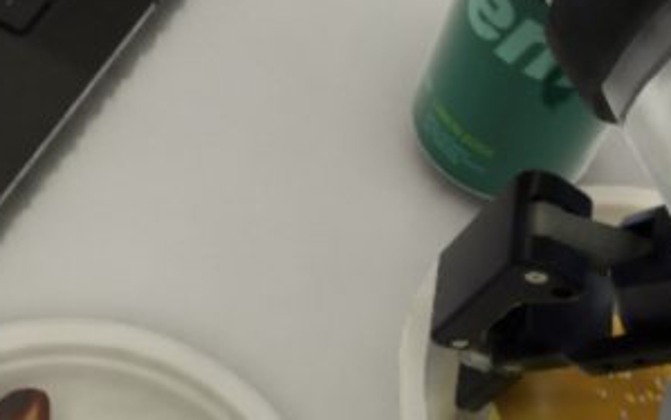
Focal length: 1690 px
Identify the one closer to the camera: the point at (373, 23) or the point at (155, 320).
The point at (155, 320).
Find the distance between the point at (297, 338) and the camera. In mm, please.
534 millimeters.
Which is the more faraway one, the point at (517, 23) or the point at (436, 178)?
The point at (436, 178).
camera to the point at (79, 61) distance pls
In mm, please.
557 millimeters.
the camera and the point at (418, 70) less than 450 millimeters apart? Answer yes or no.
No.
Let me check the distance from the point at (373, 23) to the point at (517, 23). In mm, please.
115 millimeters.
